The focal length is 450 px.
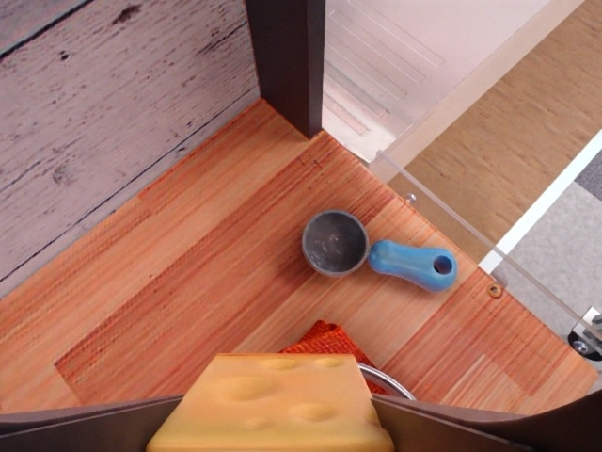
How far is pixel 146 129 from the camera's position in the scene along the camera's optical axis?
0.238 metres

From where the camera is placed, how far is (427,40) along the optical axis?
12.19 inches

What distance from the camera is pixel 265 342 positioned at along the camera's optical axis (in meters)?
0.239

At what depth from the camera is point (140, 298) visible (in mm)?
249

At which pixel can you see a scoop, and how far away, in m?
(333, 240), 0.256 m

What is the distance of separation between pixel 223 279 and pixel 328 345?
7.2cm

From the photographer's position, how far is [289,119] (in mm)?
285

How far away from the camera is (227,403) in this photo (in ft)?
0.275

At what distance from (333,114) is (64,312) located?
19.7 centimetres

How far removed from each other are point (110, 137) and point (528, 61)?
41.1 cm

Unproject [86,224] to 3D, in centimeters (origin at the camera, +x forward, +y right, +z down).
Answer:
(25.9, -12.4, -0.1)

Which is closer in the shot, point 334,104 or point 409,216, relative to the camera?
point 409,216

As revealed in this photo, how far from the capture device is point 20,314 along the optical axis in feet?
0.812

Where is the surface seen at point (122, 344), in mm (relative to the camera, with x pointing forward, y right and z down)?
(241, -95, 63)

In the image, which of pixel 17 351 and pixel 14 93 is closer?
pixel 14 93

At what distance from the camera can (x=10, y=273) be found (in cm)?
24.2

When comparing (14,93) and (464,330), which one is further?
(464,330)

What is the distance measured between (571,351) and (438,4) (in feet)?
0.799
